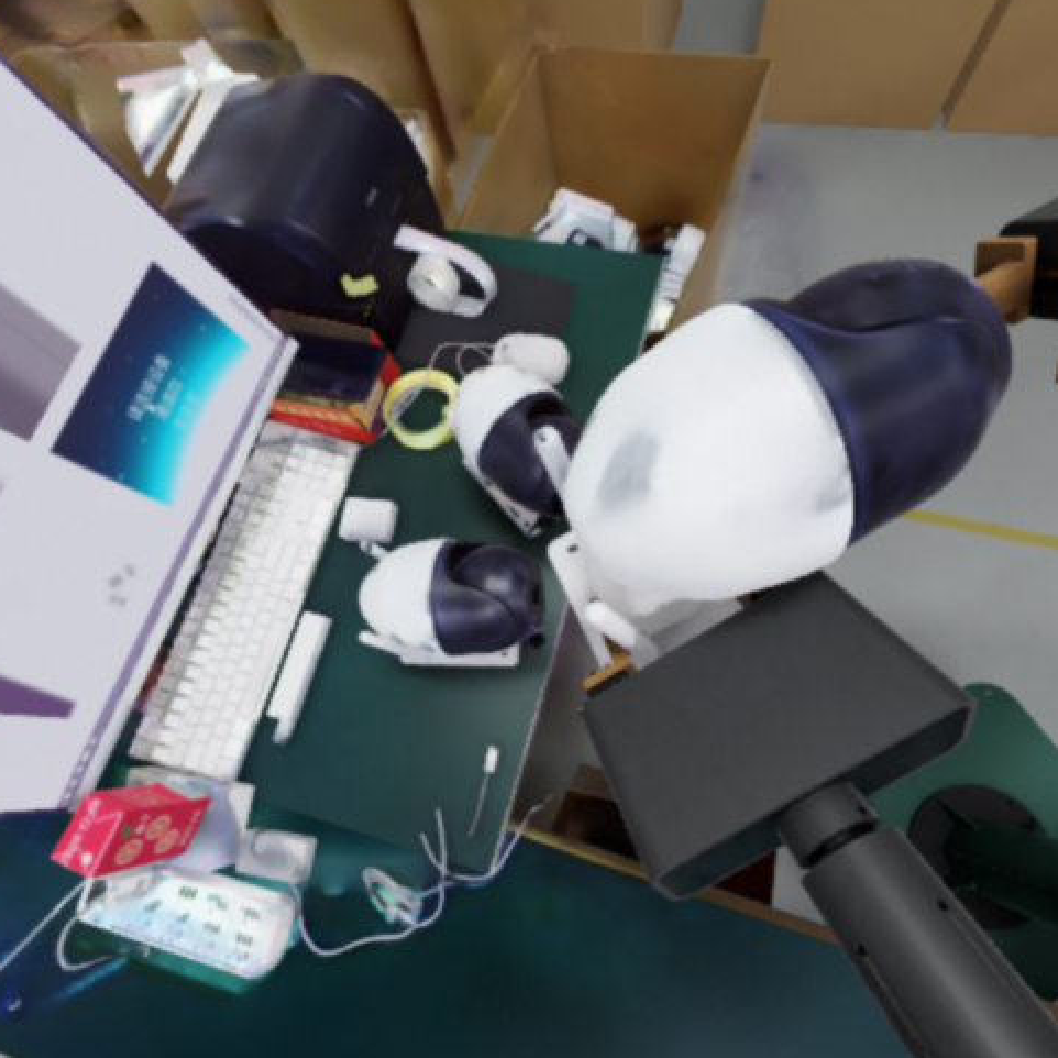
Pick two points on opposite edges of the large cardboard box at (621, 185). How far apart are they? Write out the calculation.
True size ≈ 47.8 cm
Opposite edges: (486, 154), (738, 213)
Apparent size = √((738 − 486)² + (213 − 154)²) = 259 px
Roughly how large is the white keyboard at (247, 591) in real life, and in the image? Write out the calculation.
True size ≈ 45.4 cm
Opposite edges: (180, 771), (308, 429)
Apparent size = √((308 − 180)² + (771 − 429)²) = 365 px
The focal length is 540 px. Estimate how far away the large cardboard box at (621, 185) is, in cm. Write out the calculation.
Depth = focal length × true size / apparent size = 540 × 47.8 / 259 = 99.7 cm
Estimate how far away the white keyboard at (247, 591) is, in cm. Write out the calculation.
Depth = focal length × true size / apparent size = 540 × 45.4 / 365 = 67.2 cm
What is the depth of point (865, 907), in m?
0.180
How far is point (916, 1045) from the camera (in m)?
0.163
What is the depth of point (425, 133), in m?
1.040
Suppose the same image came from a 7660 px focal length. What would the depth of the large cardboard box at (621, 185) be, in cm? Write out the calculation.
Depth = focal length × true size / apparent size = 7660 × 47.8 / 259 = 1413.7 cm
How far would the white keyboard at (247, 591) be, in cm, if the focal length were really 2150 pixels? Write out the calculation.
Depth = focal length × true size / apparent size = 2150 × 45.4 / 365 = 267.4 cm
